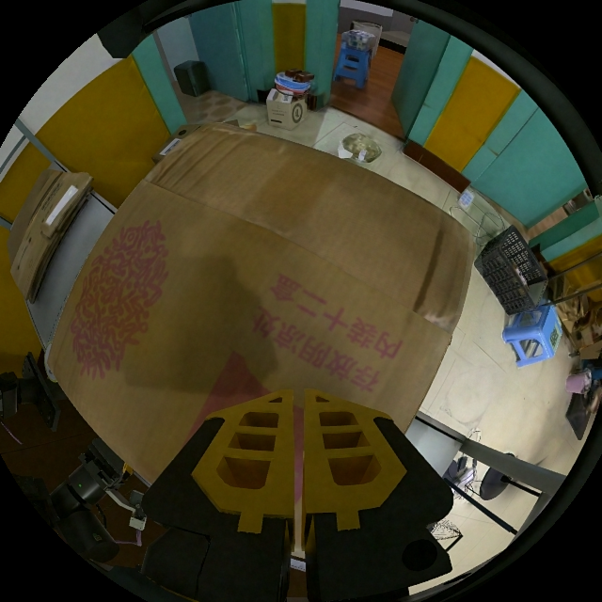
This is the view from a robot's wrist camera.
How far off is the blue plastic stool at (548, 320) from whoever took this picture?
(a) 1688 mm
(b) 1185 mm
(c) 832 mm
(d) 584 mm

c

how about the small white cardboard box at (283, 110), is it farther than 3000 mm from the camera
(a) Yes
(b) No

b

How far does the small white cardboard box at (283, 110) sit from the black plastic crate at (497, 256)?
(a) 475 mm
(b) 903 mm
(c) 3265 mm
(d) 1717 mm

d

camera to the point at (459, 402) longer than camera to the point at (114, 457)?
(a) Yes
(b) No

a

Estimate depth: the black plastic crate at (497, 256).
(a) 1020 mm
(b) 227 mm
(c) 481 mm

a

